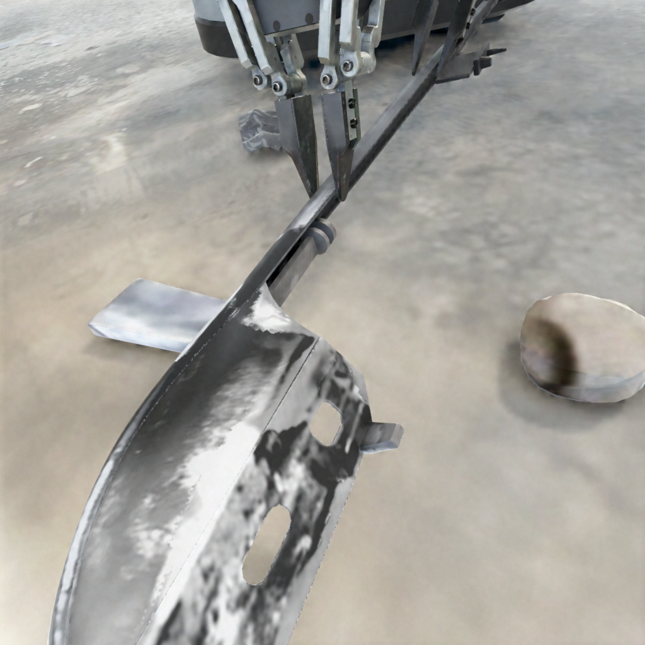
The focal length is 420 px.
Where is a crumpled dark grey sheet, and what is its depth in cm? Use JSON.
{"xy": [256, 131], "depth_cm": 55.5}
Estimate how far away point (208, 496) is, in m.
0.134
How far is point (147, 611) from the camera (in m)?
0.114
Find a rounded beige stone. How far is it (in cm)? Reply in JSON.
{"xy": [572, 326], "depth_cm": 24.5}
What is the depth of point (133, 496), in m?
0.138
